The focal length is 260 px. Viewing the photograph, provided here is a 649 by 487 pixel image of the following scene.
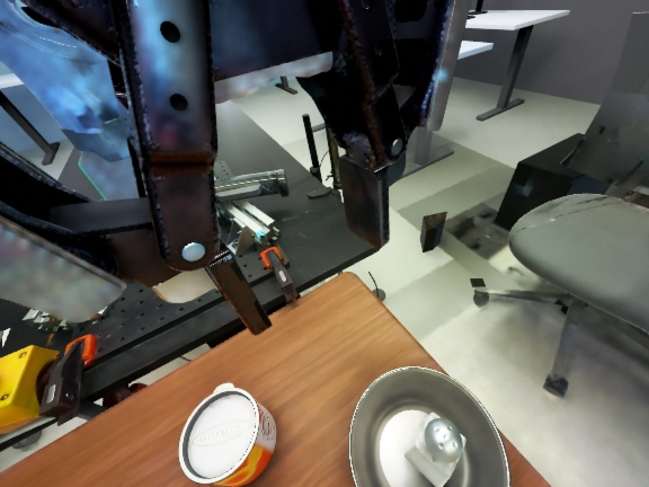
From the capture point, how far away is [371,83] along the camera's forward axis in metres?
0.062

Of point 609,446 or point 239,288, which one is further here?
point 609,446

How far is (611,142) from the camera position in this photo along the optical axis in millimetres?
760

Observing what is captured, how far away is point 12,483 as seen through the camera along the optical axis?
0.918ft

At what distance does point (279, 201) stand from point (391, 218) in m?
1.232

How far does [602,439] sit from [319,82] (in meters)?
1.325

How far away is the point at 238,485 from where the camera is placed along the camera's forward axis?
23.7cm

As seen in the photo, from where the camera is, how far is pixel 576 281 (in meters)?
0.616

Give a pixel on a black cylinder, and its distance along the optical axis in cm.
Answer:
(254, 180), 47.4 cm

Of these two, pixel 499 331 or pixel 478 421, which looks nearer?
pixel 478 421

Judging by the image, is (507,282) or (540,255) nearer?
(540,255)

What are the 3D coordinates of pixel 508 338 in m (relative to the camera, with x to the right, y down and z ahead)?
(0.782, 0.398, 1.033)

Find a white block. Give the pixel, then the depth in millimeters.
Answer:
(436, 459), 184 millimeters

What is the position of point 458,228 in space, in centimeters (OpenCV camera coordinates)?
(82.5, -9.2, 152.0)

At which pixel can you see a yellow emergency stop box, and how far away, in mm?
(10, 396), 292 mm

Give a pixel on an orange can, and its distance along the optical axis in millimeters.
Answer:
(267, 426), 244 millimeters

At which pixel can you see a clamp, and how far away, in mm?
(291, 294), 363 mm

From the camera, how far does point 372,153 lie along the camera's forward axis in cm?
8.7

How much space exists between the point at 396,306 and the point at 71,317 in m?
1.276

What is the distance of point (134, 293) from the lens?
428 mm

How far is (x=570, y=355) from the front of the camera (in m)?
0.947

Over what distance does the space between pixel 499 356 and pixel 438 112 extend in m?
1.233
